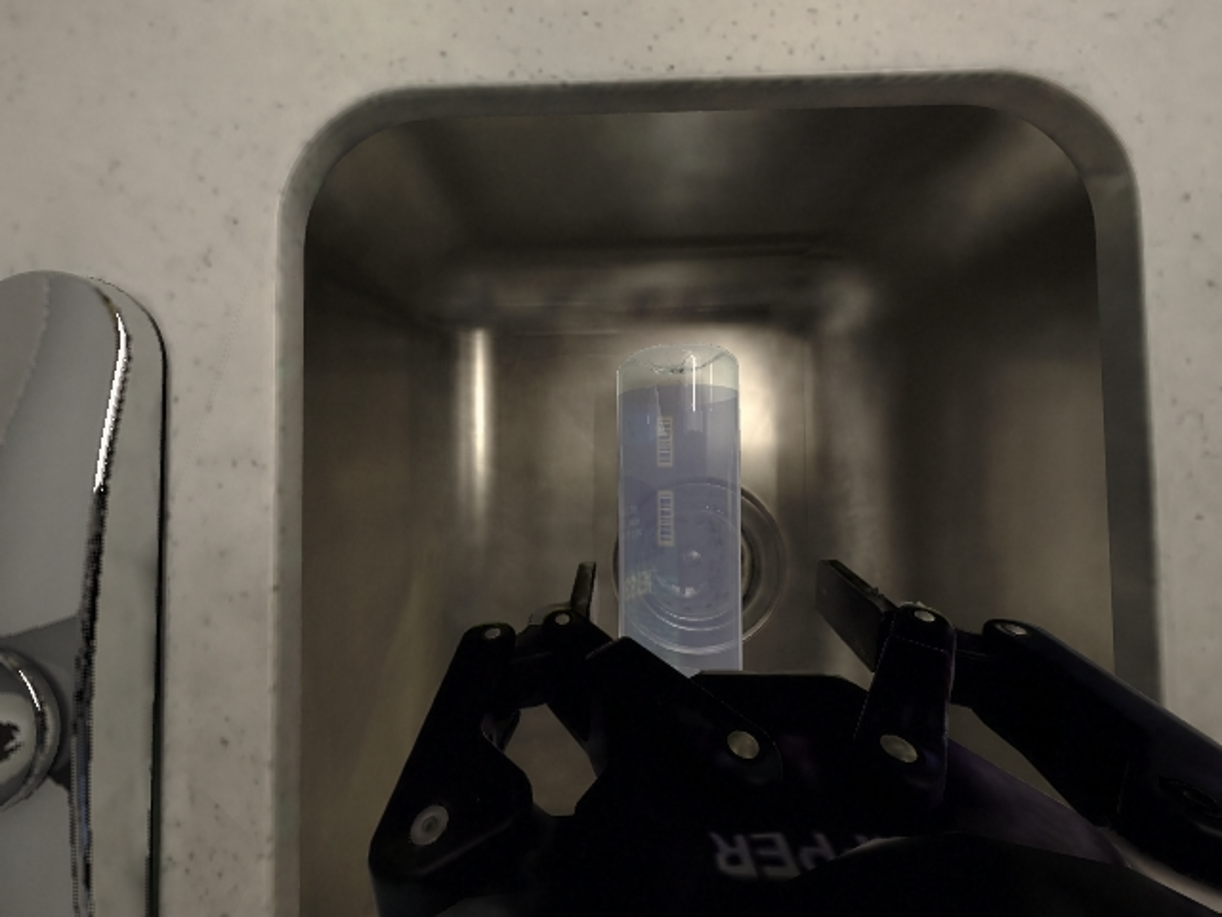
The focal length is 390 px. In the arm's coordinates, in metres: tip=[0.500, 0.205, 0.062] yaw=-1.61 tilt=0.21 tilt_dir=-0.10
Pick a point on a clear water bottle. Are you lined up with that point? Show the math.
Clear water bottle: pixel (692, 442)
Going straight down, the gripper lands at: (686, 551)
Offset right in the picture ≈ 0.004 m
Offset up in the picture ≈ 0.055 m
Picture right, in the arm's axes = (cos(yaw), sin(yaw)) = (cos(-1.61), sin(-1.61)) = (-0.039, -0.999)
Picture up, in the arm's axes = (-sin(yaw), cos(yaw)) = (0.999, -0.039)
Move = offset right × picture right + offset up × picture up = 0.004 × (-0.039, -0.999) + 0.055 × (0.999, -0.039) = (0.055, -0.006) m
Target = tip + move = (0.500, 0.205) + (0.055, -0.006) = (0.555, 0.199) m
Distance to move = √(0.055² + (-0.006)²) = 0.055 m
Lined up (within 0.02 m)? 0.055 ≥ 0.02, so no
